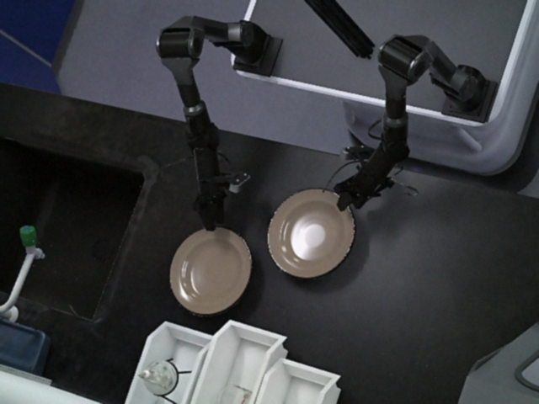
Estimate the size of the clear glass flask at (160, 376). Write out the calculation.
True size ≈ 8.3 cm
Opposite edges: (146, 388), (173, 366)
Size in pixels = √((173 - 146)² + (388 - 366)²) = 35 px
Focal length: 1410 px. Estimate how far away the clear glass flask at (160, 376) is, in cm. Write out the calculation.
Depth = focal length · true size / size in pixels = 1410 · 8.3 / 35 = 334.4 cm
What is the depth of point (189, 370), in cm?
349.3
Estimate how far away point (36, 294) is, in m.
4.12
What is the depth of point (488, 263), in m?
3.27
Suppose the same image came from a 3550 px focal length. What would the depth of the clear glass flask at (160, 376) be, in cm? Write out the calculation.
Depth = focal length · true size / size in pixels = 3550 · 8.3 / 35 = 841.9 cm
